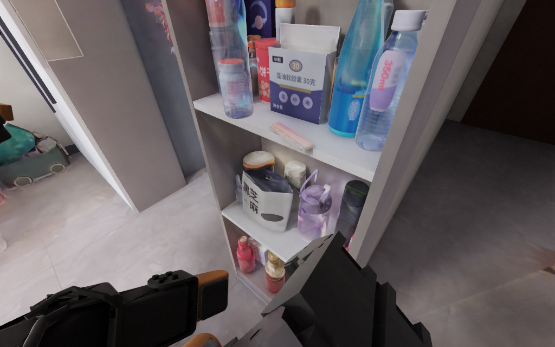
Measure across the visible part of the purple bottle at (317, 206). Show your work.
True size ≈ 8.7 cm
Edge pixels: (299, 205), (331, 207)
Apparent size = √((331 - 299)² + (207 - 205)²) = 32 px
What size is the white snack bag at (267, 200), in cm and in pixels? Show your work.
True size ≈ 18.9 cm
Edge pixels: (267, 170), (267, 229)
Apparent size = 229 - 170 = 59 px
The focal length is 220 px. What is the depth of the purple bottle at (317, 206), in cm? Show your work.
Distance = focal length × true size / apparent size = 220 × 8.7 / 32 = 59.8 cm
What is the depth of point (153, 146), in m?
1.30
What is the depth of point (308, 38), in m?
0.38
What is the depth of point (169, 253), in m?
1.17
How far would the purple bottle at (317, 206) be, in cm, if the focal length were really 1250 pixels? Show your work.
Distance = focal length × true size / apparent size = 1250 × 8.7 / 32 = 339.8 cm
